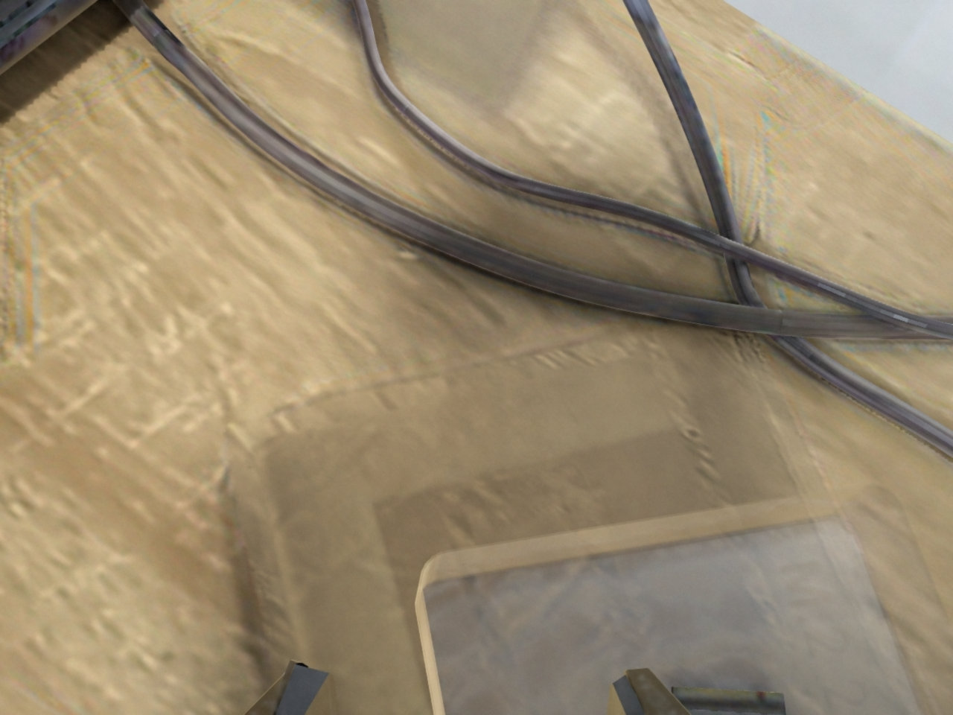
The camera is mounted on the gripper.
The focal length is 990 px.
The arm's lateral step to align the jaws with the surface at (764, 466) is 2.4 inches to the right.
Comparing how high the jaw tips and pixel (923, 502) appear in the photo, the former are lower.
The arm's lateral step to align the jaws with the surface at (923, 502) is 3.7 inches to the right.
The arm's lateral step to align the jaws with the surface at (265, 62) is 1.9 inches to the left.
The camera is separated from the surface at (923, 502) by 8.2 inches.
